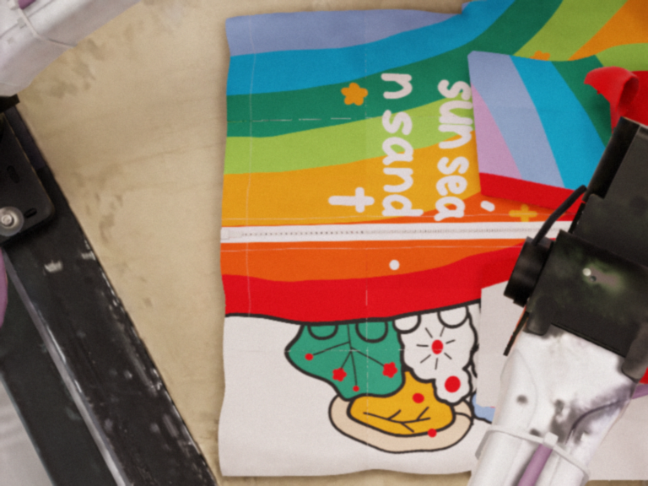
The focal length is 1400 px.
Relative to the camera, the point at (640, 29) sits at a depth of 1108 mm.
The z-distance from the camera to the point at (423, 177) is 1090 mm.
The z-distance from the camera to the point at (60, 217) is 1123 mm.
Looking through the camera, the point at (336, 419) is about 1059 mm away.
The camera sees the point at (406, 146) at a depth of 1096 mm.
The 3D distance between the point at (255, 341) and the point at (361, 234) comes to 116 mm.
